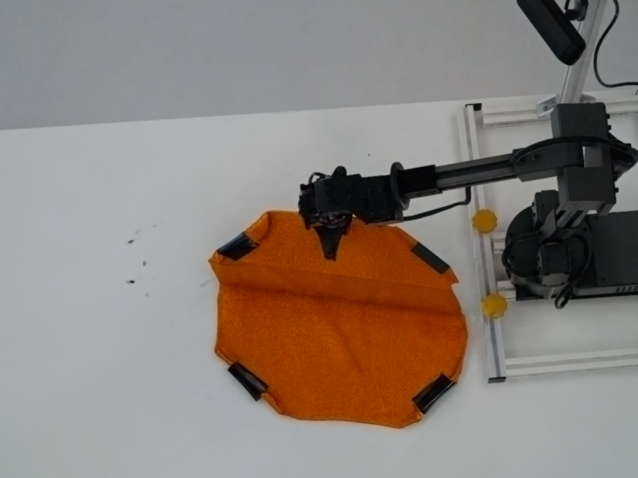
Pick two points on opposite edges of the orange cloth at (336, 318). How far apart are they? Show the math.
Real size ~ 29.5 cm
Opposite edges: (217, 308), (467, 330)
Size in the image = sqrt((467 - 217)**2 + (330 - 308)**2) = 251 px
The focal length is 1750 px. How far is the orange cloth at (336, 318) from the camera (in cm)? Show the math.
Distance from the camera = focal length * real size / size in the image = 1750 * 29.5 / 251 = 205.7 cm
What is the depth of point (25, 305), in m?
2.08
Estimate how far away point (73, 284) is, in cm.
208.2
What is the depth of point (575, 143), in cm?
169.4
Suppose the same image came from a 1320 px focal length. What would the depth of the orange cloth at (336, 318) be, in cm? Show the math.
Distance from the camera = focal length * real size / size in the image = 1320 * 29.5 / 251 = 155.1 cm
